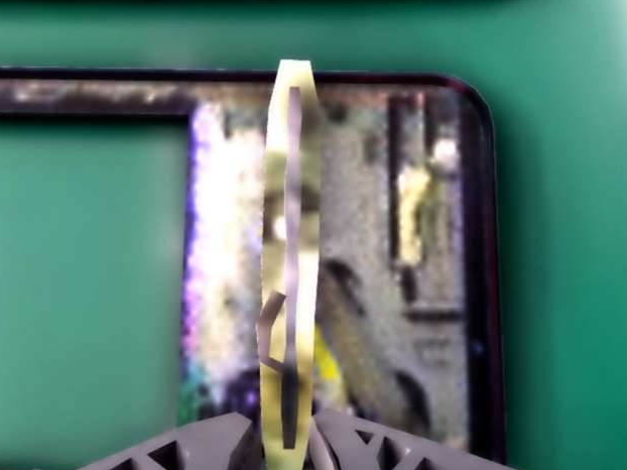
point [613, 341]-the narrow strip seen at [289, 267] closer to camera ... the narrow strip seen at [289, 267]
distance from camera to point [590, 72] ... 0.163 meters
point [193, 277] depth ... 0.145 meters
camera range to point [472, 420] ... 0.141 meters
